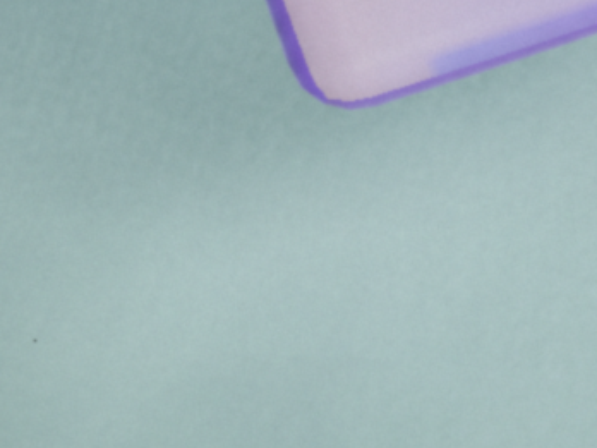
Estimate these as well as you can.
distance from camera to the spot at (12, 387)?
30.2 cm

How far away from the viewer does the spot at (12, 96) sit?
28.7 cm

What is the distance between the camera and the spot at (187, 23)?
28.2 cm

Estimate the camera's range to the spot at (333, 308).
29.5 cm

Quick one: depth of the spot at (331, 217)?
29.0 cm

